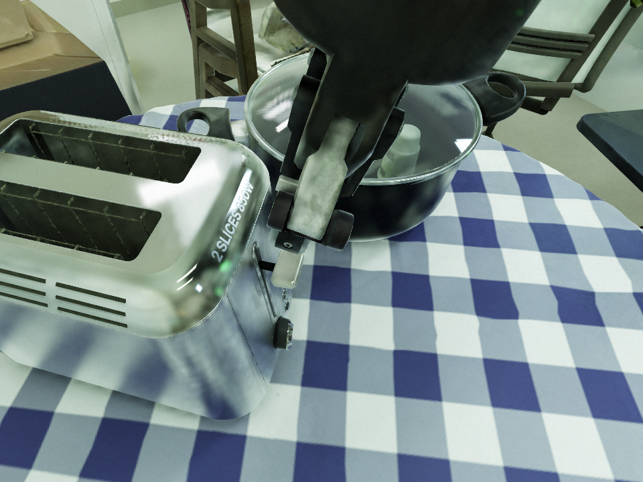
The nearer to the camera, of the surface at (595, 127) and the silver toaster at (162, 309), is the silver toaster at (162, 309).
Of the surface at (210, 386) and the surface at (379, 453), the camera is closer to the surface at (210, 386).
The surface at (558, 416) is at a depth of 342 mm.
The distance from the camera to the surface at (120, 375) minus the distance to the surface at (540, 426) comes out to -84 mm.
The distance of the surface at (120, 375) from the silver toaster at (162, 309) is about 117 mm.
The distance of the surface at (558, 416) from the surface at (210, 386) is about 289 mm.
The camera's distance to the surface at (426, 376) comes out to 353 mm.
